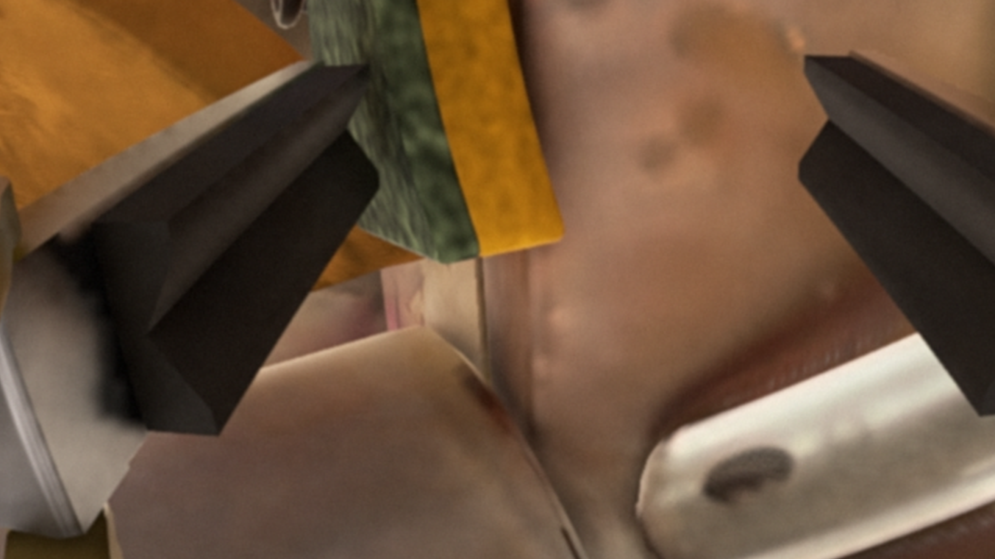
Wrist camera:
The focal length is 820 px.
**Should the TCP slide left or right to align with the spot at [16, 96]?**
left

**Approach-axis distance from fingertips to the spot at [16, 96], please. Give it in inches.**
1

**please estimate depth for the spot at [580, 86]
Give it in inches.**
5

